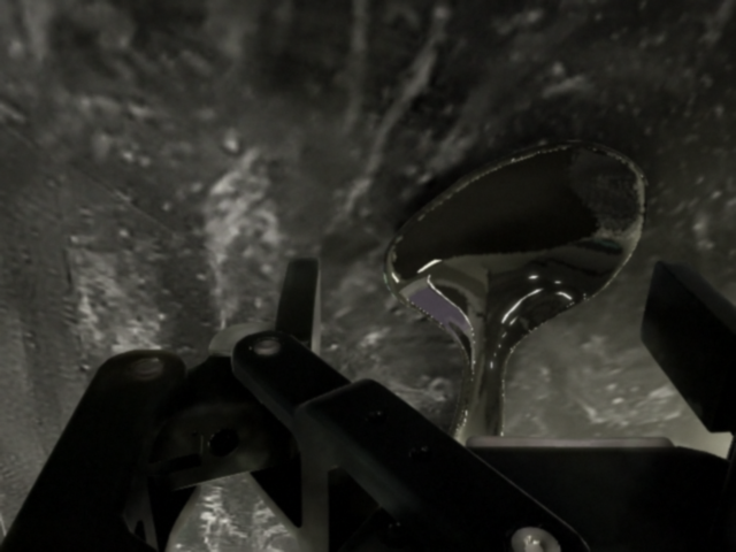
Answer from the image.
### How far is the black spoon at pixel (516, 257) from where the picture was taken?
around 174 mm

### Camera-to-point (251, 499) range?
around 282 mm

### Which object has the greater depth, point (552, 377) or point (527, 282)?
point (552, 377)

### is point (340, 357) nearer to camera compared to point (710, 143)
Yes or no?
no

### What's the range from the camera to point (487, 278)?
around 179 mm

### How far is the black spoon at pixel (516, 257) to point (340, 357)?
around 66 mm

